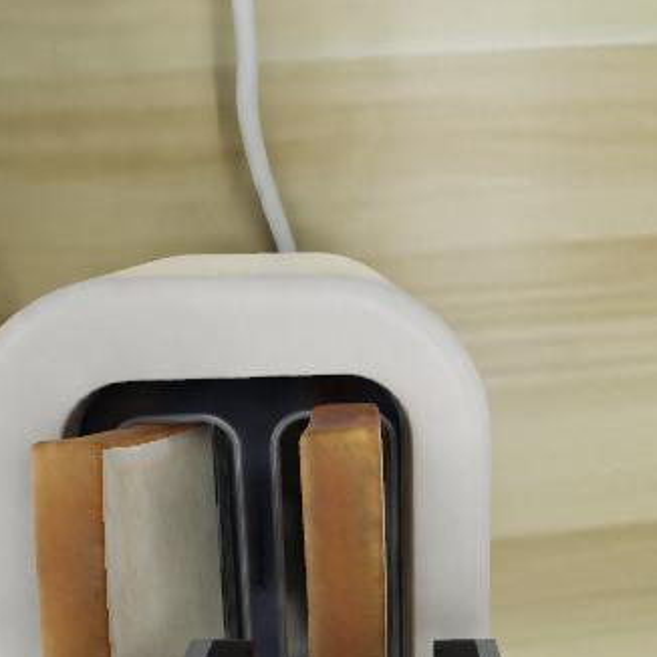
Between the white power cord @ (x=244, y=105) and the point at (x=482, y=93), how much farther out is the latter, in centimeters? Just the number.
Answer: 5.0
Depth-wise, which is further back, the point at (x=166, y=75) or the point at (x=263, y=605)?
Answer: point at (x=166, y=75)
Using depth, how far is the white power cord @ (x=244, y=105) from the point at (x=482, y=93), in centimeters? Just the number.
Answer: 10.8
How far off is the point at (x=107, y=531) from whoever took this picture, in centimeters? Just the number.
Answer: 17.3
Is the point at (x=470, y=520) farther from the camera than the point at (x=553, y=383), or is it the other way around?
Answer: point at (x=553, y=383)
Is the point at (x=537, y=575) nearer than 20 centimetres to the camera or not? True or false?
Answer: False.
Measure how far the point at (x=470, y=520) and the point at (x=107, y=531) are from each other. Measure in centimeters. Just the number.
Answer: 8.9
